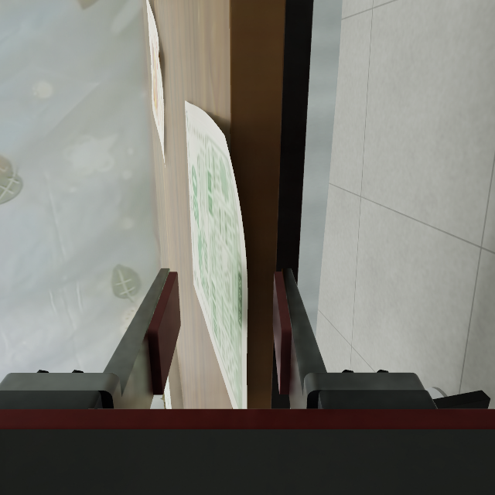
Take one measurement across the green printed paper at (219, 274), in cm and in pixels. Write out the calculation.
Real span ≈ 12.4 cm
Opposite edges: (212, 119), (225, 384)
Apparent span = √((225 − 212)² + (384 − 119)²) = 265 px
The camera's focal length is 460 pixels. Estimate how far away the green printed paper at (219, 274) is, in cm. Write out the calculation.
Distance = focal length × real span ÷ apparent span = 460 × 12.4 ÷ 265 = 21.5 cm
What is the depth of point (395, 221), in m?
1.432
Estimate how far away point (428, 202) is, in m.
1.264
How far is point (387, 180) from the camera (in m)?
1.454
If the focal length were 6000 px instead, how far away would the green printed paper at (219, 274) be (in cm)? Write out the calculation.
Distance = focal length × real span ÷ apparent span = 6000 × 12.4 ÷ 265 = 280.8 cm
